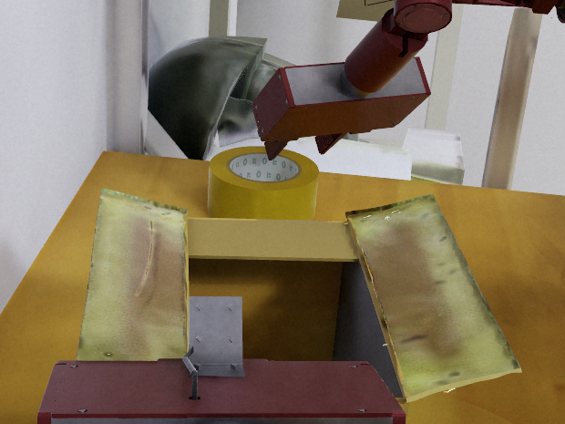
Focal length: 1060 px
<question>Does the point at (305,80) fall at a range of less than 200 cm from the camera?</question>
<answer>Yes</answer>
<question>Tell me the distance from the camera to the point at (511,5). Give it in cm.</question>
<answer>It's about 97.3 cm away.</answer>
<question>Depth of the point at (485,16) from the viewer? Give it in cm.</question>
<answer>Looks like 264.0 cm.</answer>
